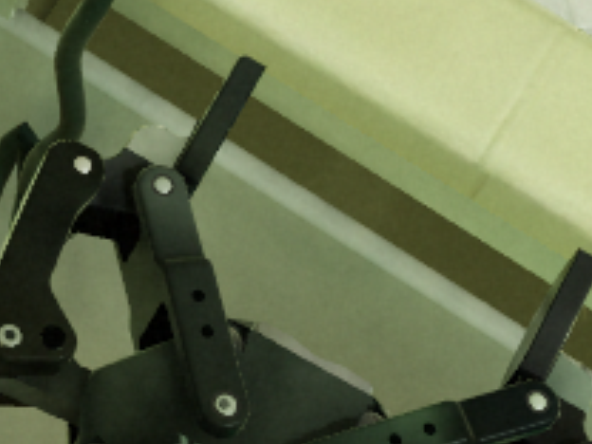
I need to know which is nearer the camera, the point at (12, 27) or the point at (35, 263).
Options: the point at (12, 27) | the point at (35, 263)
the point at (35, 263)
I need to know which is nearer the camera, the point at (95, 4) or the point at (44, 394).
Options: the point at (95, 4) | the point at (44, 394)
the point at (44, 394)
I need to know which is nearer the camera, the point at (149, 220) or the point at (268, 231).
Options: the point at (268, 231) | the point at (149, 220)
the point at (149, 220)
